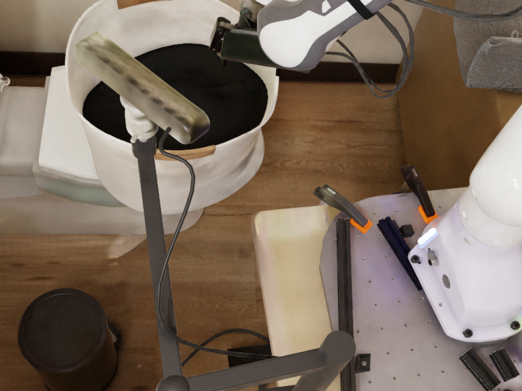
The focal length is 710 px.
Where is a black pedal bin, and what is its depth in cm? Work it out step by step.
Location: (62, 335)
Opposite edges: (35, 370), (105, 317)
Size in pixels = sqrt((105 - 35)**2 + (370 - 317)**2) = 88 px
Physical size ~ 19.0 cm
Distance = focal length * physical size / size in pixels = 710 * 19.0 / 88 = 153.3 cm
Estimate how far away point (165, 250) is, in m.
0.799
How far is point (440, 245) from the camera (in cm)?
111.1
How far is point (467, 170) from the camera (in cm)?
168.2
